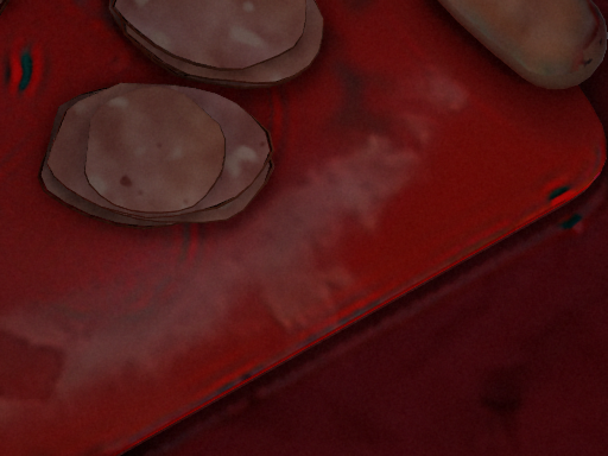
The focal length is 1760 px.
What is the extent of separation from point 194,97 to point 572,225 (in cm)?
12.3

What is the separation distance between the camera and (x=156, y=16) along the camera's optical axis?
525 millimetres

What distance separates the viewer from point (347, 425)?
1.712ft

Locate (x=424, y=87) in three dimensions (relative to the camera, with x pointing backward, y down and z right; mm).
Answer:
(-539, -43, 37)

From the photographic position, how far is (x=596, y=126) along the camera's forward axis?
541 millimetres

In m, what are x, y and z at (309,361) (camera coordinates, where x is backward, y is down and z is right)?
(-0.526, 0.040, 0.002)

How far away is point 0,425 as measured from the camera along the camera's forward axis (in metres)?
0.504

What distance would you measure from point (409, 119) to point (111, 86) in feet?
0.299

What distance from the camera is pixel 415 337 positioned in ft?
1.738

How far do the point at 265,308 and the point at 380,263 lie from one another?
37mm

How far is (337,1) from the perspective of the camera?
54.4 centimetres

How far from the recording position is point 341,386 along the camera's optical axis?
1.722 feet

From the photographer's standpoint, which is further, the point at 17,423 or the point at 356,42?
the point at 356,42

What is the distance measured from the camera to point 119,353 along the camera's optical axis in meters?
0.512

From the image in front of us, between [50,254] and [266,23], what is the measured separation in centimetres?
9.5

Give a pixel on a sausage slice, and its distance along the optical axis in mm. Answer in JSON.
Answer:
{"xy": [248, 150], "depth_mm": 520}
